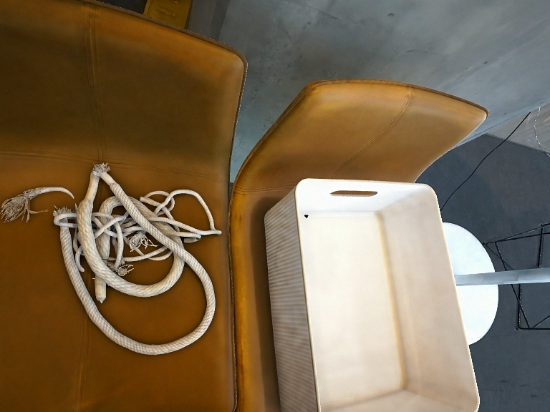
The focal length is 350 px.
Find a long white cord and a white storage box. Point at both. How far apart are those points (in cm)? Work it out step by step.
Long white cord: pixel (197, 237), depth ≈ 57.3 cm
White storage box: pixel (361, 268), depth ≈ 71.4 cm
Difference across the image ≈ 31.6 cm
Depth difference = 71.4 - 57.3 = 14.1 cm
Straight-line distance = √(difference across the image² + depth difference²) = √(31.6² + 14.1²) = 34.6 cm
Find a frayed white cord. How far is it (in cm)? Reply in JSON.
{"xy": [16, 204], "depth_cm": 52.1}
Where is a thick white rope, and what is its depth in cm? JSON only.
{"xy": [93, 256], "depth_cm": 51.7}
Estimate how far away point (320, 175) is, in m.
0.687
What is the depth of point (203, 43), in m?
0.400
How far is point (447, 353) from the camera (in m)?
0.603
